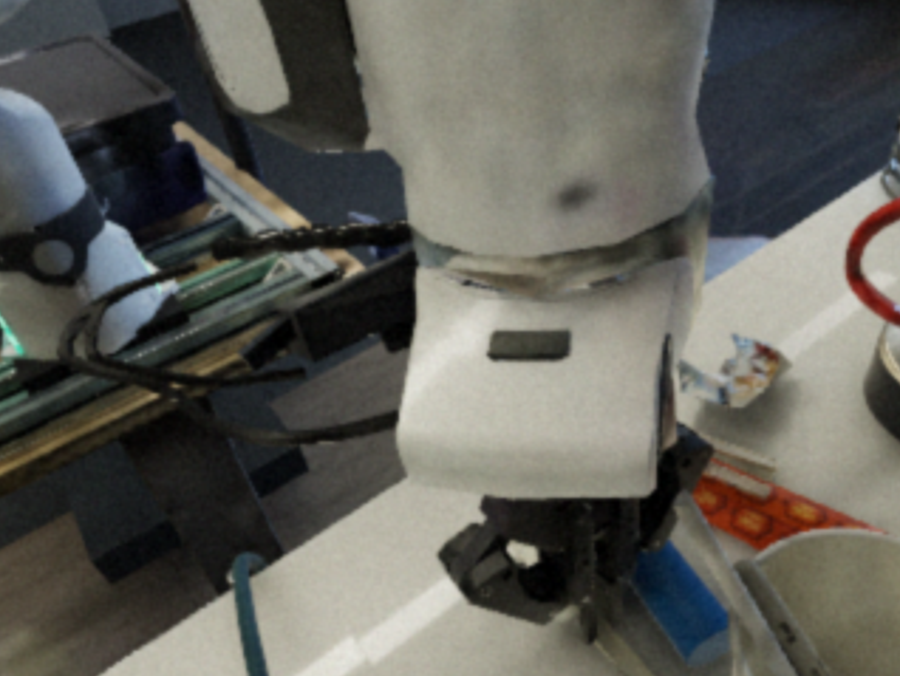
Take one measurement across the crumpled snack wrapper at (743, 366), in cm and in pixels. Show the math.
True span ≈ 6.4 cm
Edges: (686, 395), (777, 350)
Apparent span = √((777 - 686)² + (395 - 350)²) = 102 px
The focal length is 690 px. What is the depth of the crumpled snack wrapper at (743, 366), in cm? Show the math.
Depth = focal length · true span / apparent span = 690 · 6.4 / 102 = 43.3 cm
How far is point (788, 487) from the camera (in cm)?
39.4
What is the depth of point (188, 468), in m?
0.849
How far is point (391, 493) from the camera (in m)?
0.428
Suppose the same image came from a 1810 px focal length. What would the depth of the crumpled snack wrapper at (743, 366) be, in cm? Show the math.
Depth = focal length · true span / apparent span = 1810 · 6.4 / 102 = 113.6 cm
